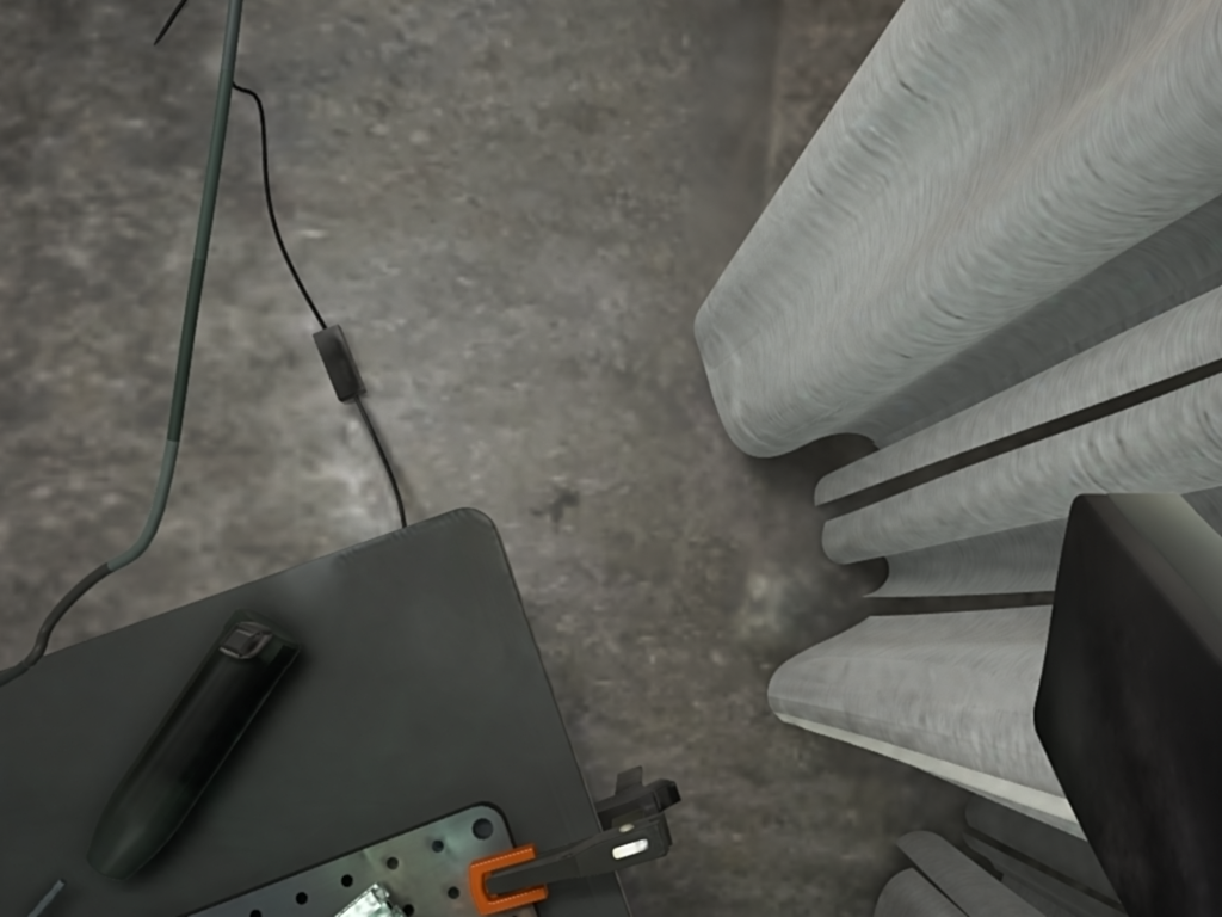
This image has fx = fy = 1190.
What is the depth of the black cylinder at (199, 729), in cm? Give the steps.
Physical size ~ 15.6 cm
Opposite edges: (102, 876), (272, 621)
Size in the image = sqrt((272 - 102)**2 + (876 - 621)**2) = 306 px
Depth = focal length * physical size / size in the image = 1190 * 15.6 / 306 = 60.7 cm
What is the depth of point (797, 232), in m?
1.002
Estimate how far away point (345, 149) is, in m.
1.513
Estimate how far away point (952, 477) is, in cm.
89.5
